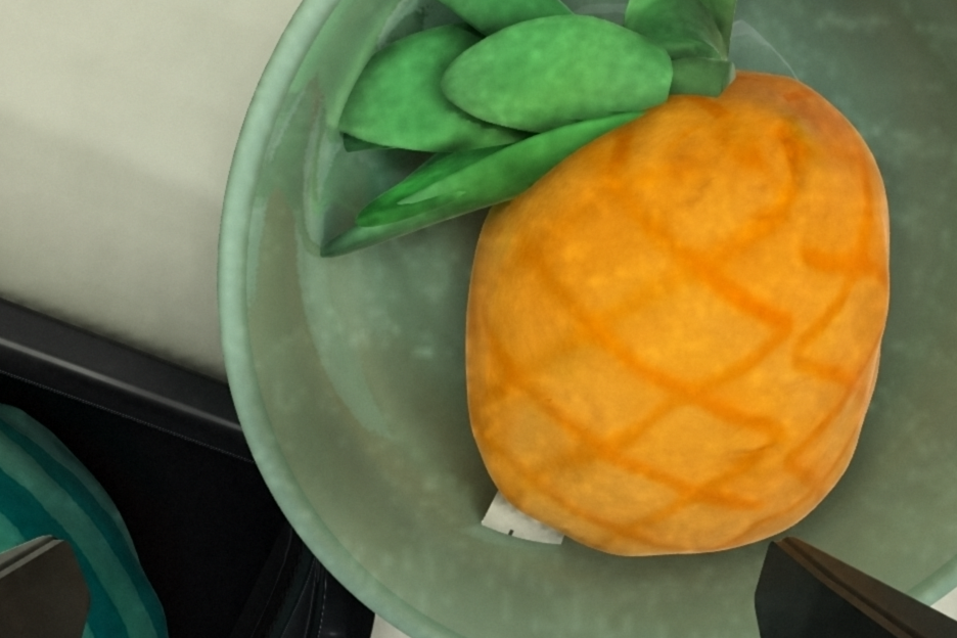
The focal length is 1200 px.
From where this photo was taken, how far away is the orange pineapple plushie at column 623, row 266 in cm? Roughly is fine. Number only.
20

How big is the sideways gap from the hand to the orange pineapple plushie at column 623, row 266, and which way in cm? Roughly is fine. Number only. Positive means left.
-3

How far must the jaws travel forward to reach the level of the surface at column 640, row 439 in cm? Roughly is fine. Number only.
6

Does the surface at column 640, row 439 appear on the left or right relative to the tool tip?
right

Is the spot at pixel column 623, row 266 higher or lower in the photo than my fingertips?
higher

